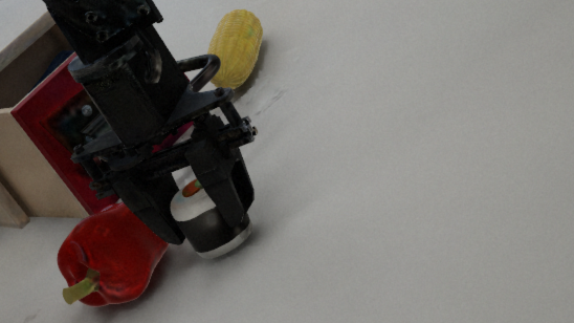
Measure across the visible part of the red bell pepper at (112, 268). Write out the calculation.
Actual size ≈ 5.1 cm
Edge pixels: (71, 231), (140, 294)
Size in the image = √((140 − 71)² + (294 − 231)²) = 93 px
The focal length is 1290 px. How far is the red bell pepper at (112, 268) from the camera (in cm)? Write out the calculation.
Depth = focal length × actual size ÷ size in the image = 1290 × 5.1 ÷ 93 = 70.7 cm
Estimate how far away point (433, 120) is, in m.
0.678
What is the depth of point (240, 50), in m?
0.865
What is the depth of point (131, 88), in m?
0.642
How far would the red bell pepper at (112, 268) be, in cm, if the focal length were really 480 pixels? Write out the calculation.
Depth = focal length × actual size ÷ size in the image = 480 × 5.1 ÷ 93 = 26.3 cm
